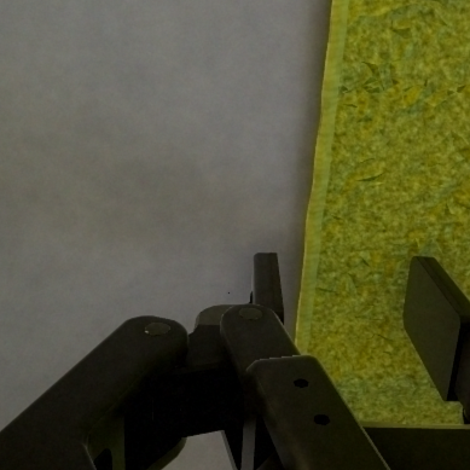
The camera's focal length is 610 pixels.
gripper has to go left to reach the point at <137, 148>?
Options: No | Yes
Answer: Yes
aim check on the point at <382, 378>, tolerance 3 cm
Options: No | Yes
Answer: No
For the fingertips to meet the point at <347, 52>, what sideways, vertical and forward/back shift is required?
Options: 0.1 cm right, 6.1 cm down, 1.3 cm forward | 0.1 cm right, 6.1 cm up, 1.3 cm forward
Answer: 0.1 cm right, 6.1 cm up, 1.3 cm forward
Robot self-check: advance 3.7 cm in gripper direction; still short of the point at <137, 148>?
Options: Yes | No
Answer: No
How far forward, along the gripper's axis, is the point at <382, 378> from the tips of the jaws (cm)?
Answer: 1.1 cm.
